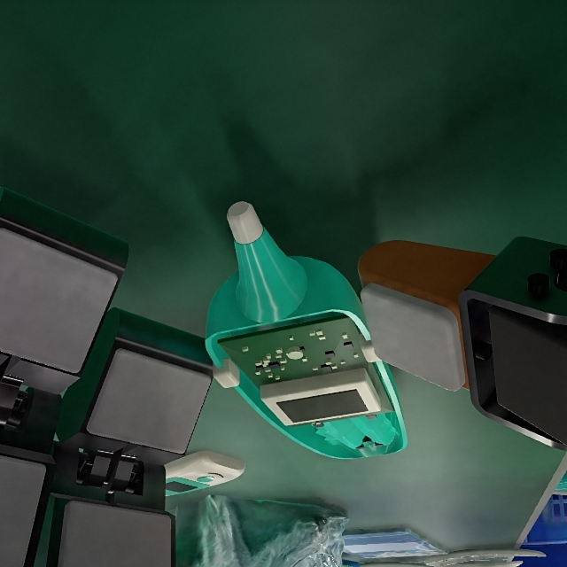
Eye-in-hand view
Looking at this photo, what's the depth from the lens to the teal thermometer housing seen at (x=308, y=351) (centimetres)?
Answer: About 15.6cm
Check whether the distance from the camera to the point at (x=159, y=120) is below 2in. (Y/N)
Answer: N
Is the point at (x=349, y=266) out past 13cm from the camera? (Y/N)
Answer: Y
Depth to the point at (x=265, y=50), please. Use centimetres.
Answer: About 11.9cm
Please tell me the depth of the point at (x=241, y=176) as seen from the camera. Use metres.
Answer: About 0.151m
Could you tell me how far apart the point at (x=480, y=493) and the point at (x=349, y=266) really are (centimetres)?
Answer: About 32.3cm
